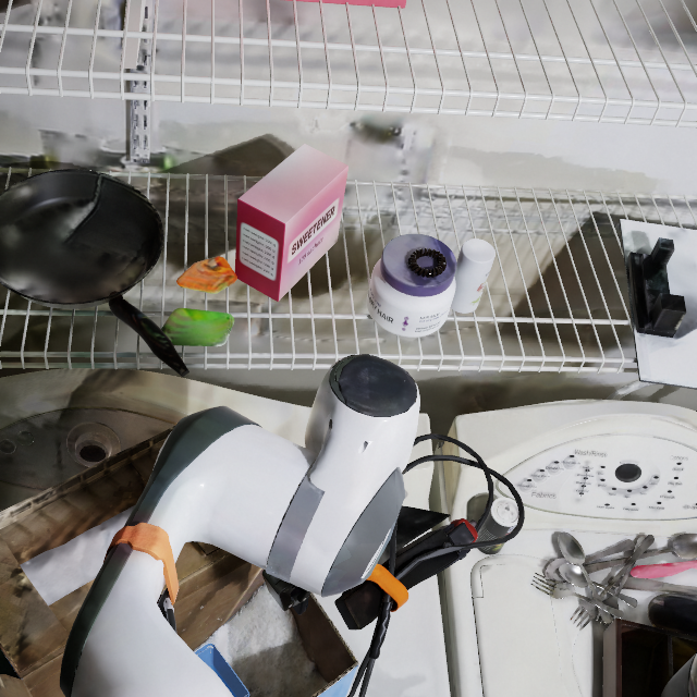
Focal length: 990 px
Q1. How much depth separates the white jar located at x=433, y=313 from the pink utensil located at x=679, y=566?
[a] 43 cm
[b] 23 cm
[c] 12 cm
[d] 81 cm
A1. [b]

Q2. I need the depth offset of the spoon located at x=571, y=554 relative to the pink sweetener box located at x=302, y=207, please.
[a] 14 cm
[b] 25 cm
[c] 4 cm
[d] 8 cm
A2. [b]

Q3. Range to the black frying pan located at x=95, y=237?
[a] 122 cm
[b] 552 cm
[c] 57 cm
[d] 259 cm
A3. [a]

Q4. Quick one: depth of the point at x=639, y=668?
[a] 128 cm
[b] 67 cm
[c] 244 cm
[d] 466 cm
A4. [a]

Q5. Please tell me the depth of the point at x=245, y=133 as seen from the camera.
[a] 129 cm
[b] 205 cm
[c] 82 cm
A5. [a]

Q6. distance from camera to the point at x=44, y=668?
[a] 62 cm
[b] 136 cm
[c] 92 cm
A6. [c]

